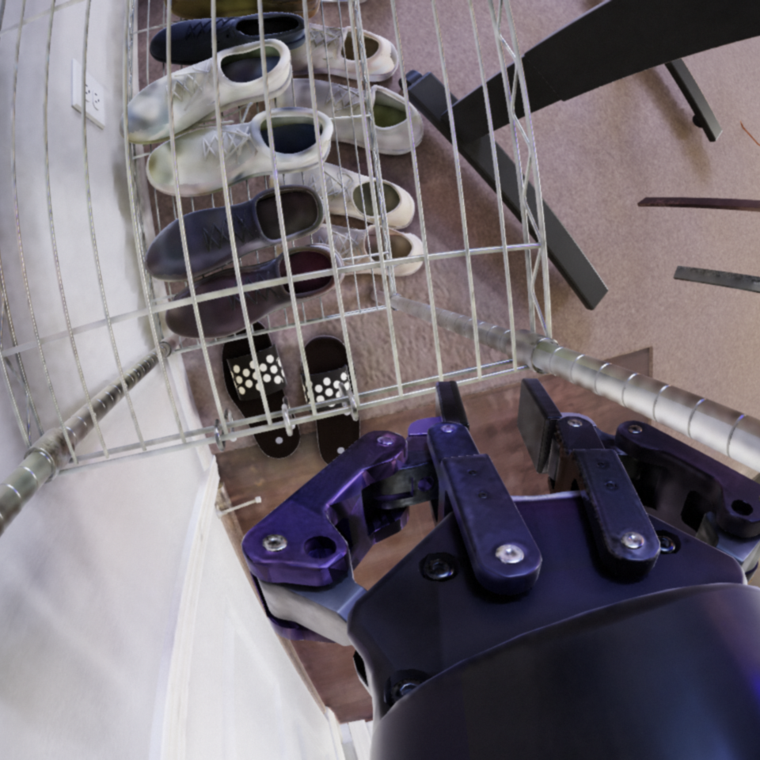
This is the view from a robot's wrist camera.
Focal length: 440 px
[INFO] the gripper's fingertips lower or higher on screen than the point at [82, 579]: Higher
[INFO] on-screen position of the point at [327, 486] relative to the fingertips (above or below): Below
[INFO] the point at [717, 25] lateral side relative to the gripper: Right
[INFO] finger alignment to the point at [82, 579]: Left: 12.2 inches and down: 7.3 inches
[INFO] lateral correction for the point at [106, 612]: Left: 11.9 inches
